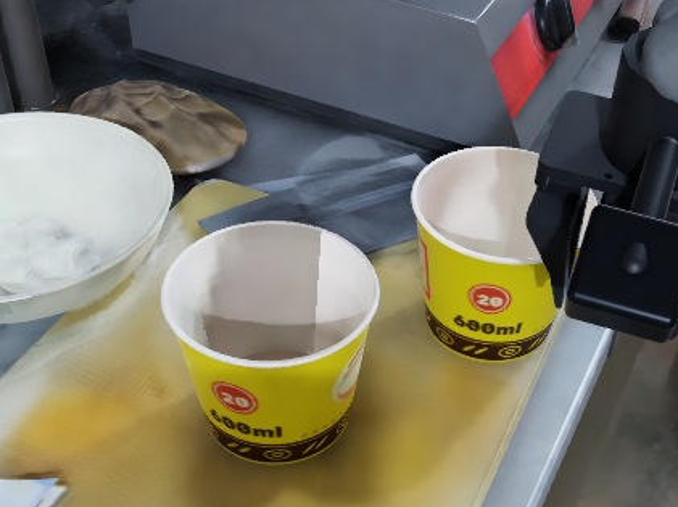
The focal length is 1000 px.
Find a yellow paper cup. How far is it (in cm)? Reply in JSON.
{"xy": [258, 375], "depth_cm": 50.5}
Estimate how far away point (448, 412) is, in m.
0.615
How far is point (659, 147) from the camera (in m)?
0.401
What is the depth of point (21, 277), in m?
0.671
